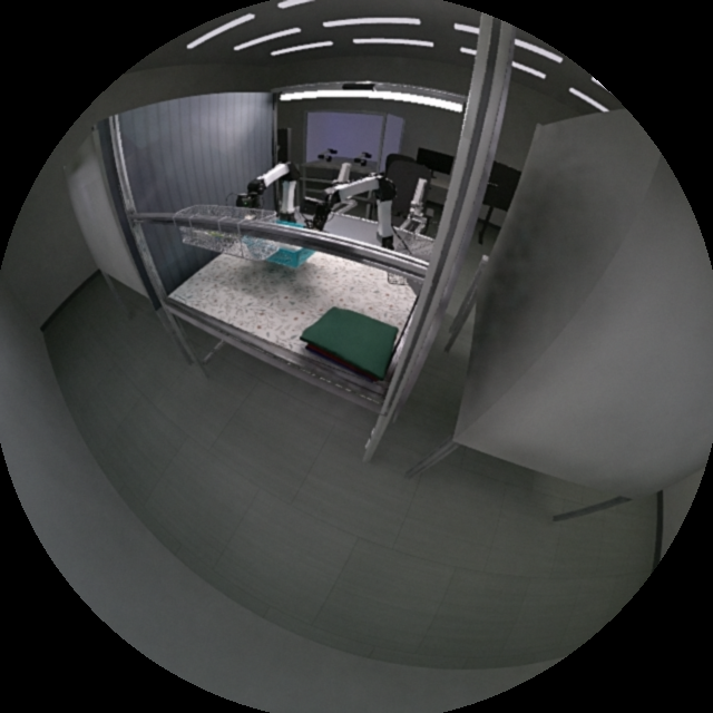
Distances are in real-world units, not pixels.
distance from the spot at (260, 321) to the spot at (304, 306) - 7.5 inches
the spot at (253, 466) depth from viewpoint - 50.3 inches
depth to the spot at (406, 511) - 47.2 inches
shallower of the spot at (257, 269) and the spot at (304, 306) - The spot at (304, 306)
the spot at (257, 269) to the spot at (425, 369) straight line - 51.7 inches
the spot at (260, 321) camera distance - 36.7 inches
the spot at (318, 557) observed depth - 39.7 inches
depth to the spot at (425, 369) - 71.4 inches
